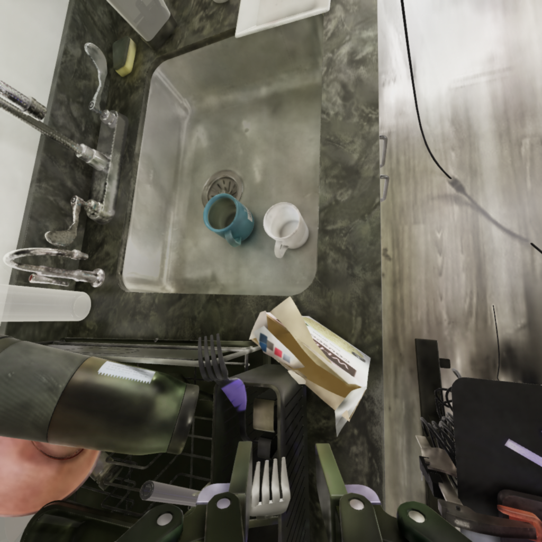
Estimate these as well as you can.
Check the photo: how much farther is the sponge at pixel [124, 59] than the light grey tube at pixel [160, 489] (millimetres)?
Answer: The sponge at pixel [124, 59] is more remote from the camera than the light grey tube at pixel [160, 489] by 433 mm.
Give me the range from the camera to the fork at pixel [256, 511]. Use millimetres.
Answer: The z-distance from the camera to the fork at pixel [256, 511] is 183 mm.
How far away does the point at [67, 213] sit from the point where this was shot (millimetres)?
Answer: The point at [67, 213] has a depth from the camera of 539 mm.
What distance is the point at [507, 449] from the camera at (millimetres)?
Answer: Relative to the camera, the point at [507, 449] sits at a depth of 364 mm.
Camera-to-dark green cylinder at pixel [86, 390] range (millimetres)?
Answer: Looking through the camera, the dark green cylinder at pixel [86, 390] is about 222 mm away.
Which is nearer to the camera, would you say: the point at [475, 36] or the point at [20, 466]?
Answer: The nearer to the camera, of the point at [475, 36] and the point at [20, 466], is the point at [20, 466].
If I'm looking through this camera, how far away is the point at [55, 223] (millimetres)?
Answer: Along the camera's viewing axis, the point at [55, 223] is 519 mm out.
